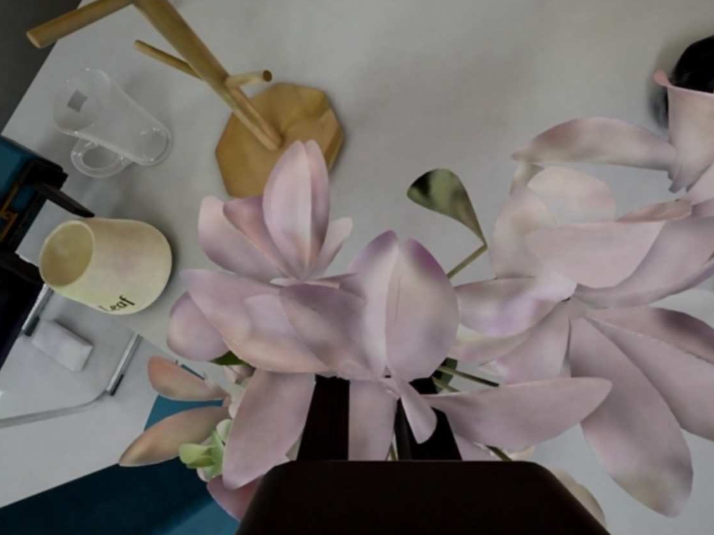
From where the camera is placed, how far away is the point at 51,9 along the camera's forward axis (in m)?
0.81

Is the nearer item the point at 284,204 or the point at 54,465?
the point at 284,204

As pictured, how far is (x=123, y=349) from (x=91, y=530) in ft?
3.37

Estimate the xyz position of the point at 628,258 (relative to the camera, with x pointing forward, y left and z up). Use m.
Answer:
(0.075, -0.056, 0.002)

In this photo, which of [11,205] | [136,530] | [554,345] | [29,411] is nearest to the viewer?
[554,345]

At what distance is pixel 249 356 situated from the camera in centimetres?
8.4

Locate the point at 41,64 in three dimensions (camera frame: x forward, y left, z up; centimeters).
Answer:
(82.9, 72.3, 46.9)

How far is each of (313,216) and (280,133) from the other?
1.227 feet

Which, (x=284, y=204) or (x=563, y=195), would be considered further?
(x=284, y=204)

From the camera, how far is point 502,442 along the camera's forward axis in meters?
0.07

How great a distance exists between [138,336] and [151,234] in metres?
1.07

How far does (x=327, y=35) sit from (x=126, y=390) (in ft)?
4.41

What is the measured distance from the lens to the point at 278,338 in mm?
91

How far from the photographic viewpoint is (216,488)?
9.5 cm

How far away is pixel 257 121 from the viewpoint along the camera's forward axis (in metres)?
0.38

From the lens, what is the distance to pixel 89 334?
1.38 m

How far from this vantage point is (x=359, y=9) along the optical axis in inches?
17.81
